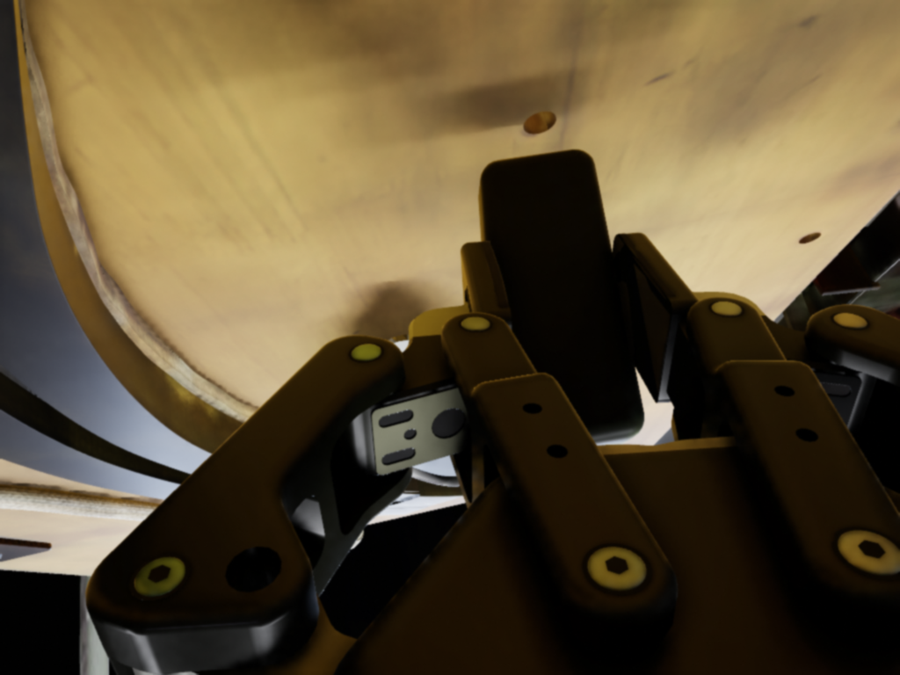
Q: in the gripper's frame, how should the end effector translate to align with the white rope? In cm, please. Left 24 centimetres, then down 22 centimetres.
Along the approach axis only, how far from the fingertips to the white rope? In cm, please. 17 centimetres.
